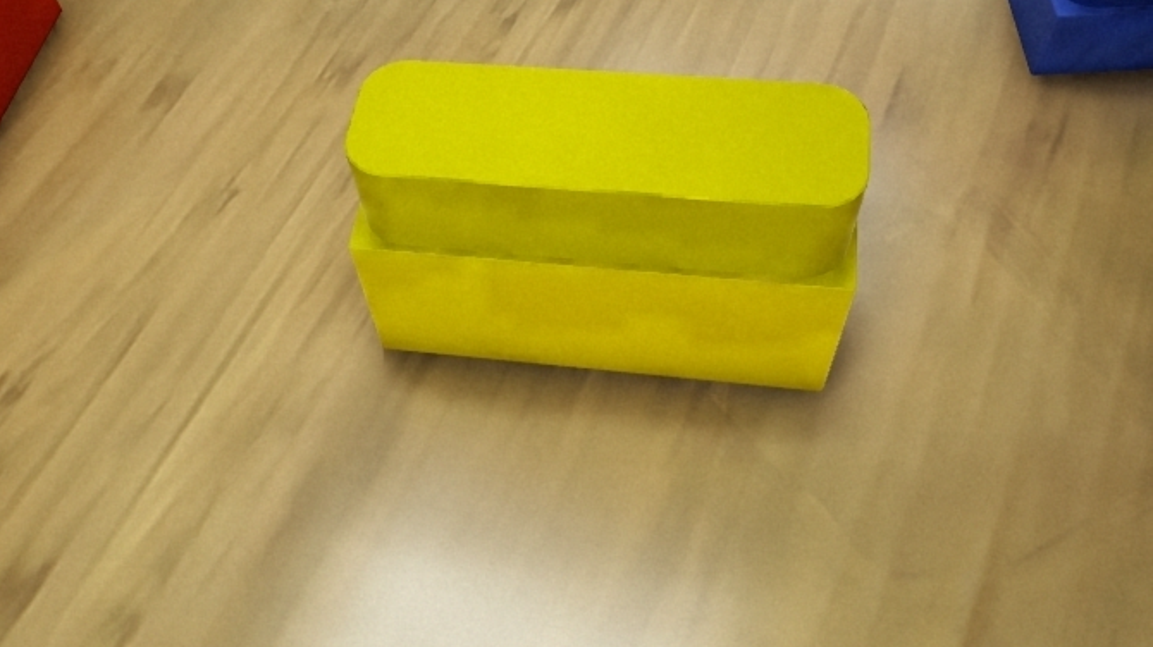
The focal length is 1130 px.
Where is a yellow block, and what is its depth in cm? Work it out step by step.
Location: (542, 166)
Opposite edges: (358, 192), (856, 241)
Apparent span = √((856 - 358)² + (241 - 192)²) = 500 px
Physical span ≈ 8.8 cm
Distance = focal length · physical span / apparent span = 1130 · 8.8 / 500 = 19.9 cm
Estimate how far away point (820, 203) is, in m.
0.187
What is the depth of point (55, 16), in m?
0.312
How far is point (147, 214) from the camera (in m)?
0.276
